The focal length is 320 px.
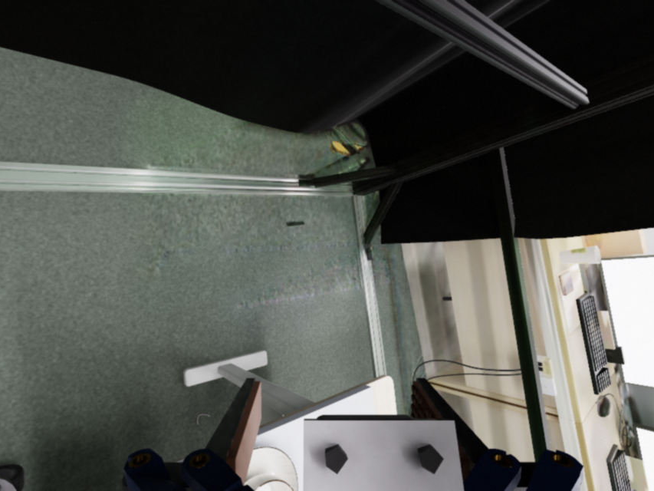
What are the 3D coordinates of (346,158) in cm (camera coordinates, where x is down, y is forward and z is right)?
(-48.5, 176.0, 10.4)

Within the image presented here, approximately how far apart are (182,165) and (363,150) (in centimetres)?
103.3

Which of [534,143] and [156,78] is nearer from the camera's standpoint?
[156,78]

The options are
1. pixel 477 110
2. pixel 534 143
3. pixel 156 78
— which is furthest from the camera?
pixel 477 110

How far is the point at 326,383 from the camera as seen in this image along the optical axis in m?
1.493

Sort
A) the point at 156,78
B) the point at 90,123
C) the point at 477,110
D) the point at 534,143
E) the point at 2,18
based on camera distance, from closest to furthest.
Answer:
the point at 2,18
the point at 90,123
the point at 156,78
the point at 534,143
the point at 477,110

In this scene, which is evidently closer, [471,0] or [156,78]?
[471,0]

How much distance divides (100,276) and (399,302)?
1.485m

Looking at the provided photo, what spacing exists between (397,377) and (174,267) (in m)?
1.337

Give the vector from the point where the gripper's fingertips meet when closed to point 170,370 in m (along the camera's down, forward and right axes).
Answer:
(0.365, 0.917, -0.559)

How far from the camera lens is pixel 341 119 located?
1.607 metres

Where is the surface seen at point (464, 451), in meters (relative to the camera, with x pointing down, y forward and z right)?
(0.071, 0.111, 0.047)

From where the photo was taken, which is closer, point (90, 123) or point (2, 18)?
point (2, 18)

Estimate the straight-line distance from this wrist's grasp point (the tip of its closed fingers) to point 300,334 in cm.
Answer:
131.3

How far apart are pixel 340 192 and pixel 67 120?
1.147m

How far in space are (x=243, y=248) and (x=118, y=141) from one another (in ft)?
1.923

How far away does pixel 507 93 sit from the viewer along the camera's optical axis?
1.306 m

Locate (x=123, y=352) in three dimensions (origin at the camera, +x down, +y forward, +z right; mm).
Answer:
(352, 1009, -674)

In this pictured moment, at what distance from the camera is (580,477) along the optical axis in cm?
9.6

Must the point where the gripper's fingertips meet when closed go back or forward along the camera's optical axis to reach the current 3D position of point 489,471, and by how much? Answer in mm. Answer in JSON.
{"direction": "back", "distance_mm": 76}

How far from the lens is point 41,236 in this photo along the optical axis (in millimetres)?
914

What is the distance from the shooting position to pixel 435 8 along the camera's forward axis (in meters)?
0.474

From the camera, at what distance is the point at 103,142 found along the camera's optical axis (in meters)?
1.043

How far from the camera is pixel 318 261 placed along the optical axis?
1552 millimetres

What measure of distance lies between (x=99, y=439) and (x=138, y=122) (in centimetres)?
106.7

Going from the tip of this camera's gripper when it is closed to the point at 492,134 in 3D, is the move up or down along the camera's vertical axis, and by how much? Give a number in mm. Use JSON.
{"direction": "up", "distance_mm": 474}

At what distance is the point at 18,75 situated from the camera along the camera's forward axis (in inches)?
36.33
